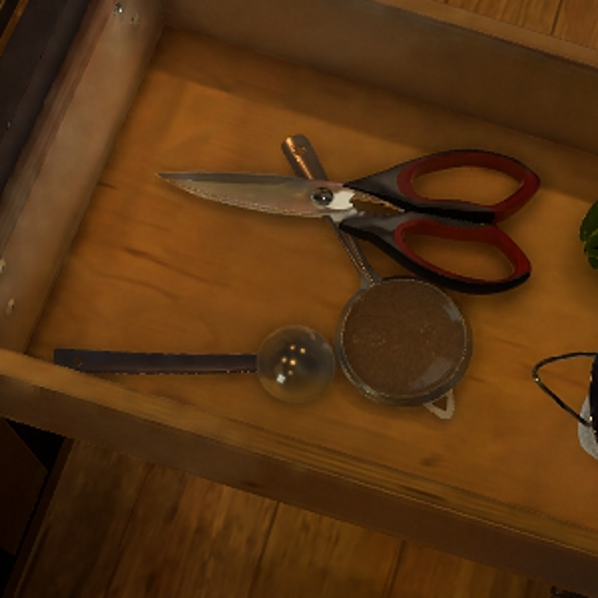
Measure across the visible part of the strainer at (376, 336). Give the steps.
Real size ~ 7.3 cm
Edges: (349, 380), (414, 275)
Size in the image = sqrt((414 - 349)**2 + (380 - 275)**2) = 123 px
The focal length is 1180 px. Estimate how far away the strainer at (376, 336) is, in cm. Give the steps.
Distance = focal length * real size / size in the image = 1180 * 7.3 / 123 = 70.0 cm
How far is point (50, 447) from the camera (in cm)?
105.1
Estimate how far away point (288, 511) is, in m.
1.23
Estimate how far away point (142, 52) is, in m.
0.69
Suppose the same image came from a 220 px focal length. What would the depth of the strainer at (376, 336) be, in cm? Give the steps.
Distance = focal length * real size / size in the image = 220 * 7.3 / 123 = 13.1 cm
